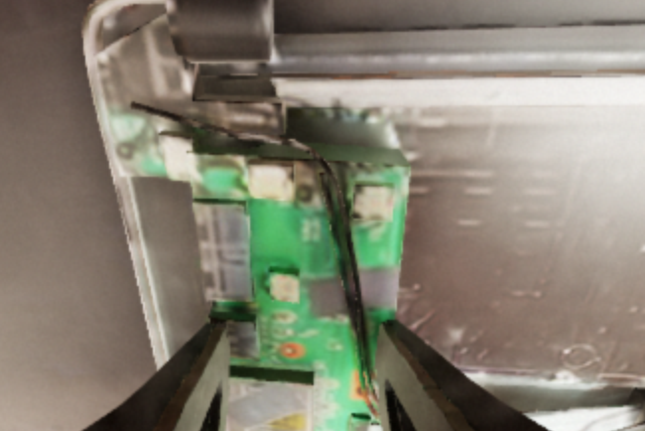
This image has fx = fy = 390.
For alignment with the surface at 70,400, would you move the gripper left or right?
left
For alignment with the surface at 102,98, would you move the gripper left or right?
left
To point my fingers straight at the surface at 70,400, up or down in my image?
down
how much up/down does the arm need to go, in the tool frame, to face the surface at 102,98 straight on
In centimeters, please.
up 5.6
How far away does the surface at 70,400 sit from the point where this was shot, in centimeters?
15.2
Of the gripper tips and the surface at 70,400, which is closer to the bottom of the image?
the surface at 70,400
